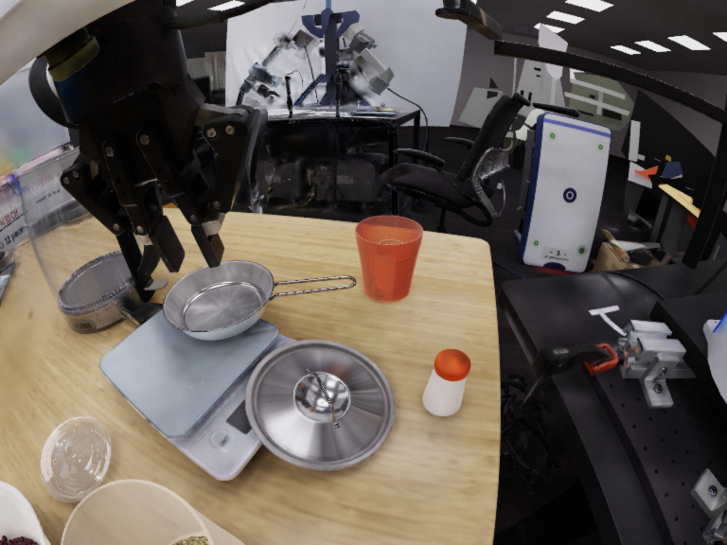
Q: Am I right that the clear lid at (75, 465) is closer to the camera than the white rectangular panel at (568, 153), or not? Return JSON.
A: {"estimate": true}
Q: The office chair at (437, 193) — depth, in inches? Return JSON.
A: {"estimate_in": 55.3}
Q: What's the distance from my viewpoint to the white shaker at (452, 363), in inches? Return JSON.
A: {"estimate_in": 8.9}
